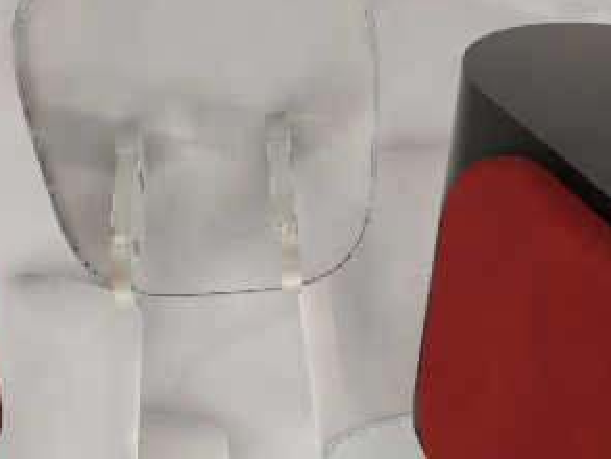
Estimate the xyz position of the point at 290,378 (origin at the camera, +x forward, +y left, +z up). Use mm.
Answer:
(188, 3, -30)

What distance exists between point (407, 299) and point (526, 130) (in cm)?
6.0

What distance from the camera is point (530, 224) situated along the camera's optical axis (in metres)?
0.06

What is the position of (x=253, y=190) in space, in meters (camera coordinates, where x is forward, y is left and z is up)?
(0.084, 0.005, 0.004)

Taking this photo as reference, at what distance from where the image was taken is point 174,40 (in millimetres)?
71

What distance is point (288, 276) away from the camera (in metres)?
0.07

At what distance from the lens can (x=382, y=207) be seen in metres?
0.14

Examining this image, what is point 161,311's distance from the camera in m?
0.17

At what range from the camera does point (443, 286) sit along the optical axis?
0.08 meters

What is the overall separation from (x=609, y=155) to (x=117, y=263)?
0.04 meters

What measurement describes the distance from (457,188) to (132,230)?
0.083 ft

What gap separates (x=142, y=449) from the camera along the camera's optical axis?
0.607 feet

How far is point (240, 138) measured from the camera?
79mm

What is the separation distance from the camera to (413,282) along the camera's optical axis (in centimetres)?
12.6

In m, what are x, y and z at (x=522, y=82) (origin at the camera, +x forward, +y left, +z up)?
(0.074, -0.017, 0.012)
